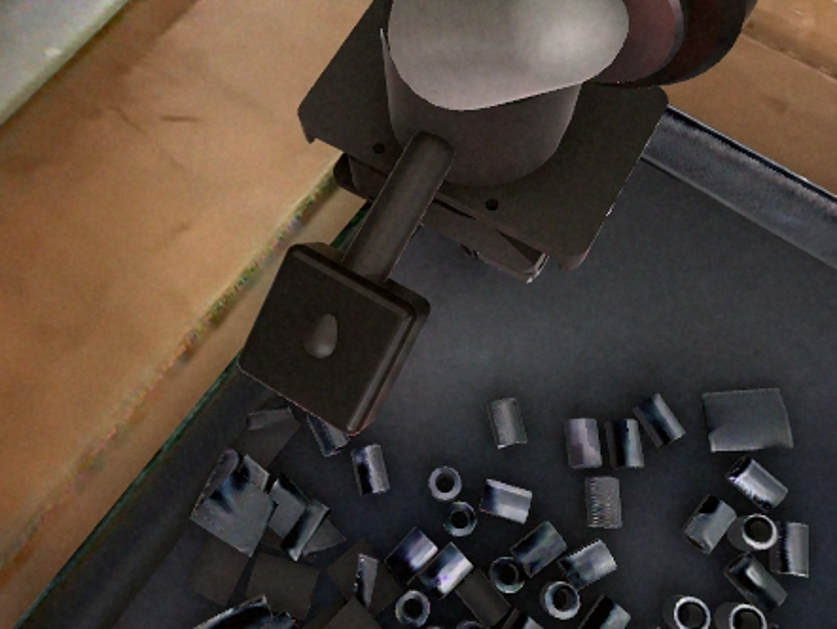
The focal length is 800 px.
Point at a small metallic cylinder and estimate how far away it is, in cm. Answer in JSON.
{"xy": [372, 468], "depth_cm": 32.7}
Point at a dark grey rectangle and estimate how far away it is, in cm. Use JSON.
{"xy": [758, 431], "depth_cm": 32.3}
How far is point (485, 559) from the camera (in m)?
0.323
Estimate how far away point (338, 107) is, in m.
0.259
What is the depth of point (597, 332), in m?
0.349
